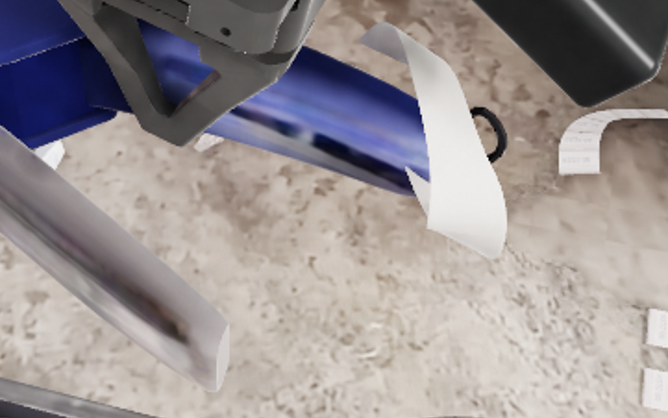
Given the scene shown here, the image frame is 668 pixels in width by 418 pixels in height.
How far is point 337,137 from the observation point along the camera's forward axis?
1.086 ft

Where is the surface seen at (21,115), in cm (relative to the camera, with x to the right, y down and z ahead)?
(-9.1, -2.7, 34.4)

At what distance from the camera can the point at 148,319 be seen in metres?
0.290

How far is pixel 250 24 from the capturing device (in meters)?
0.250

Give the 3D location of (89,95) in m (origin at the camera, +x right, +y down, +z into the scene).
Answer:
(-0.073, -0.034, 0.352)

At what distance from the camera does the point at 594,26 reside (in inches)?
10.09

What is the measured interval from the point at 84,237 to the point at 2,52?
0.202ft

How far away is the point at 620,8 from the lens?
25.9 centimetres

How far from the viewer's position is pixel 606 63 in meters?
0.262

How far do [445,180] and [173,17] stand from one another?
0.077m

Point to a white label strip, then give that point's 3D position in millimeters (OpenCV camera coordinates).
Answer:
(580, 134), at (135, -41, 669)

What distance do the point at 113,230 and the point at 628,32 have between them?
5.19 inches

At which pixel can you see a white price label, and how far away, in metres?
[659,394], 0.570 metres

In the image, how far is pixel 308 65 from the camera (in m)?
0.336

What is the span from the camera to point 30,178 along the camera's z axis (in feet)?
1.006
